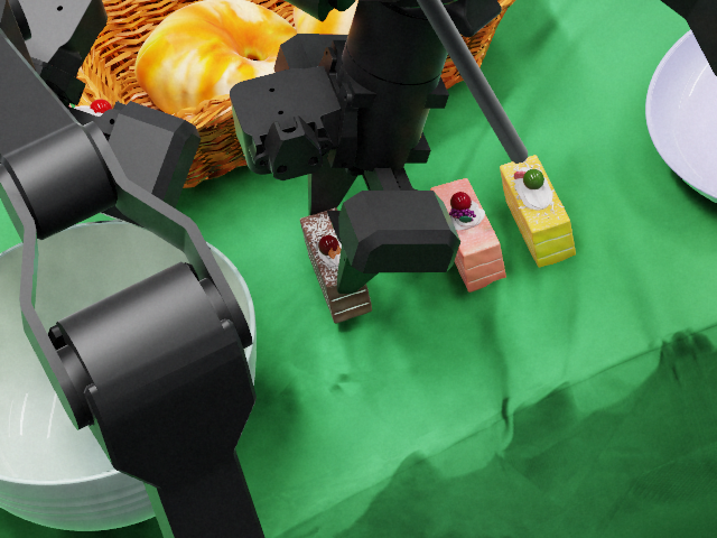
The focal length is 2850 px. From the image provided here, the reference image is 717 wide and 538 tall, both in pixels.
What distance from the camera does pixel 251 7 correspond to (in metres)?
1.87

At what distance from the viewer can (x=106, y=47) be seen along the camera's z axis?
6.210 feet

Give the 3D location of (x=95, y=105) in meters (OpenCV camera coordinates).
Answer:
(-0.150, -0.093, 1.626)

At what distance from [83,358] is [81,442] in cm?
50.7

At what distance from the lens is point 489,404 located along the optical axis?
1655 millimetres

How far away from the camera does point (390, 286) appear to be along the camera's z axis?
173.5cm

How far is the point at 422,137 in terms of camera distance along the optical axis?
1646 millimetres

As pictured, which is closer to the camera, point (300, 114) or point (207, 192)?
point (300, 114)

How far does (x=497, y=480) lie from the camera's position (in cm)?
164.9

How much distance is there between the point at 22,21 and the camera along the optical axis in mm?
1379

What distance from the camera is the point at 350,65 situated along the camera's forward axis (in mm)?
1601

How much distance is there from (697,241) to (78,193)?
59.6 centimetres

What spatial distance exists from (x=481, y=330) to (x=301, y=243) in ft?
0.47

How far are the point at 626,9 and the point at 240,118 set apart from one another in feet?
1.20

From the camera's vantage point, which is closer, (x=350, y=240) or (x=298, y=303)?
(x=350, y=240)

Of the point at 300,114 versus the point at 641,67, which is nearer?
the point at 300,114

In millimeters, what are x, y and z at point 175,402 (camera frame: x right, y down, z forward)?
(-77, 56, 1199)
